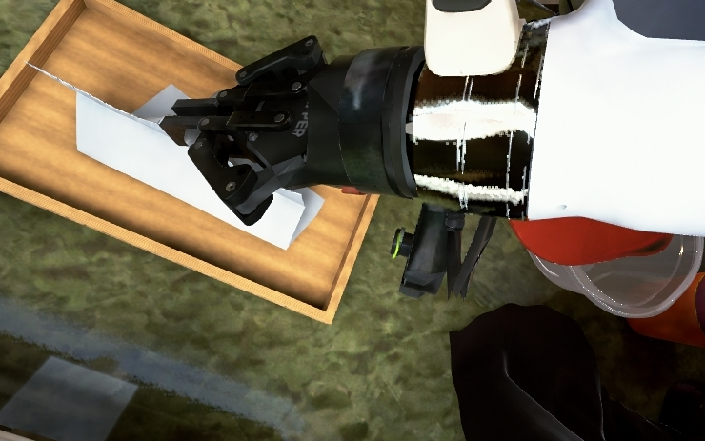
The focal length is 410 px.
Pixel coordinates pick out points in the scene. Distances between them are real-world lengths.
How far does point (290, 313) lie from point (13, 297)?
0.21 m

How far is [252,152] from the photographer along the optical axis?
9.39 inches

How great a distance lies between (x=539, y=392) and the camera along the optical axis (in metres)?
0.38

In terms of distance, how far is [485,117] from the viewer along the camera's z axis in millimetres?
155

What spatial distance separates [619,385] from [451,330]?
0.21 m

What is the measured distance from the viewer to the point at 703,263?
52.2cm

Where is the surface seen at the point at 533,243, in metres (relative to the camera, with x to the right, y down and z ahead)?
(0.154, 0.019, 0.347)

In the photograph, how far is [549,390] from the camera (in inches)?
15.37

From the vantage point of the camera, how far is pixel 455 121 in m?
0.16

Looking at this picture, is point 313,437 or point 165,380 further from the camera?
point 313,437

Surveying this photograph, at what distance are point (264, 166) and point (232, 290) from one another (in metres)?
0.16

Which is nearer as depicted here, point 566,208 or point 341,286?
point 566,208

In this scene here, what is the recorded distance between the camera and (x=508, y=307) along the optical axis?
0.42 metres

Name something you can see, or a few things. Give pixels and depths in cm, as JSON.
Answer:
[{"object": "wooden tray wall", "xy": [121, 13], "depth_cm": 34.5}]

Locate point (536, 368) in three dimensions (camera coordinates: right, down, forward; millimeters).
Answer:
(180, 144, 400)

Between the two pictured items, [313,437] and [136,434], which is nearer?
[136,434]

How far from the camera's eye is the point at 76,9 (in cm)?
34.3

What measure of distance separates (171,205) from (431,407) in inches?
11.64
